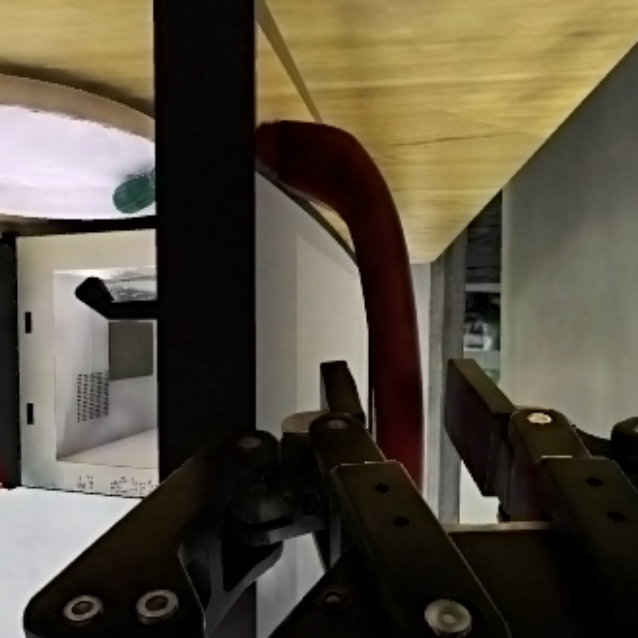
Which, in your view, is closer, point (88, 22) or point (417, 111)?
point (88, 22)

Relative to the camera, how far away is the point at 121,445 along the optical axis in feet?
2.31

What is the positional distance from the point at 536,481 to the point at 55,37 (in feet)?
0.92

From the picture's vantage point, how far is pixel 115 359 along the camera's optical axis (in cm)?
72.9

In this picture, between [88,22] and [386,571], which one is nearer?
[386,571]

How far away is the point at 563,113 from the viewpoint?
0.38 metres

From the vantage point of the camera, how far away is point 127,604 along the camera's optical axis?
7.5 centimetres

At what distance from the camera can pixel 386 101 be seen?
354 mm

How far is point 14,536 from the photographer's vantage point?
3.304ft

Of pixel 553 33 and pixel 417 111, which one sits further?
pixel 417 111

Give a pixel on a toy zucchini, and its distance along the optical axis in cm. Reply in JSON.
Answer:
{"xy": [128, 202], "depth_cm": 46.4}

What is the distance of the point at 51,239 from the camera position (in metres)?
0.62

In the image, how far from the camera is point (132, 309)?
17.2cm

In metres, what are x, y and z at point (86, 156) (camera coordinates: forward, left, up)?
(0.422, 0.168, 0.117)

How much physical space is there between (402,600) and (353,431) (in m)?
0.05

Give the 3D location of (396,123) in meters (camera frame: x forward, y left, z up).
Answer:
(0.385, -0.048, 0.122)

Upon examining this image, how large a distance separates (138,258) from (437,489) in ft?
2.03

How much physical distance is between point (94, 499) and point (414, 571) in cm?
104.8
